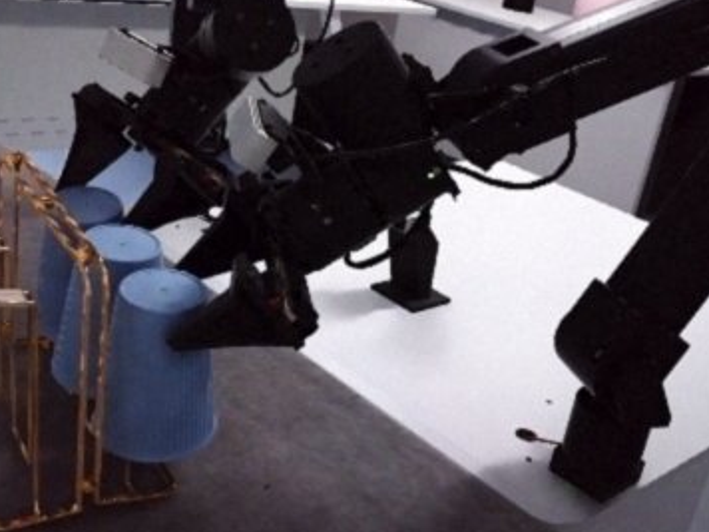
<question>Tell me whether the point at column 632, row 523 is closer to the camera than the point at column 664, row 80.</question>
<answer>Nope.</answer>
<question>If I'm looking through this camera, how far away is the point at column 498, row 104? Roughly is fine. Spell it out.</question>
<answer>Fifty-six centimetres.</answer>
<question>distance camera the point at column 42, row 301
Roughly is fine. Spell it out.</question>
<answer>Seventy-six centimetres.</answer>
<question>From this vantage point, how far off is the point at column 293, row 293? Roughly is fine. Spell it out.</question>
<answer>Fifty-five centimetres.</answer>
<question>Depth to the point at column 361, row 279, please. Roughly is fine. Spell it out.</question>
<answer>One hundred five centimetres.</answer>
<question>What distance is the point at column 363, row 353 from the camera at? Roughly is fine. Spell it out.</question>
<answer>Eighty-nine centimetres.</answer>
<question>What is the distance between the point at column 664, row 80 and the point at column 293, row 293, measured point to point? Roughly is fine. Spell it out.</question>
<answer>Twenty-seven centimetres.</answer>
